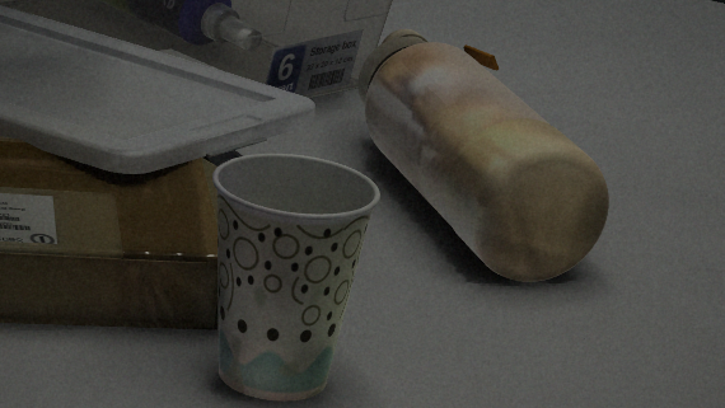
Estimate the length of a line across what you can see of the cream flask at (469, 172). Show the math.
Real span ~ 8.8 cm
Edge pixels: (434, 208), (532, 110)
Span in the image = sqrt((532 - 434)**2 + (208 - 110)**2) = 139 px
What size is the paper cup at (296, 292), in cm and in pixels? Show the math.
Real span ~ 13.2 cm
Edge pixels: (296, 155), (296, 400)
Span in the image = 400 - 155 = 245 px
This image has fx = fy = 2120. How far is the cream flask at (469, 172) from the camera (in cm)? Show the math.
Distance from the camera = focal length * real span / span in the image = 2120 * 8.8 / 139 = 134.2 cm
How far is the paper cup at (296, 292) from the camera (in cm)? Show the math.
Distance from the camera = focal length * real span / span in the image = 2120 * 13.2 / 245 = 114.2 cm
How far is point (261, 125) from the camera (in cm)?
131.9
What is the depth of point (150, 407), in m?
1.10
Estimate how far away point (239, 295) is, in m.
1.10
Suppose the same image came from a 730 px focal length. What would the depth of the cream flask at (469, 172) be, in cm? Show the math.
Distance from the camera = focal length * real span / span in the image = 730 * 8.8 / 139 = 46.2 cm
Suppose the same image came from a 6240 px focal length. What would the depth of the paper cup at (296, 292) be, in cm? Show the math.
Distance from the camera = focal length * real span / span in the image = 6240 * 13.2 / 245 = 336.2 cm
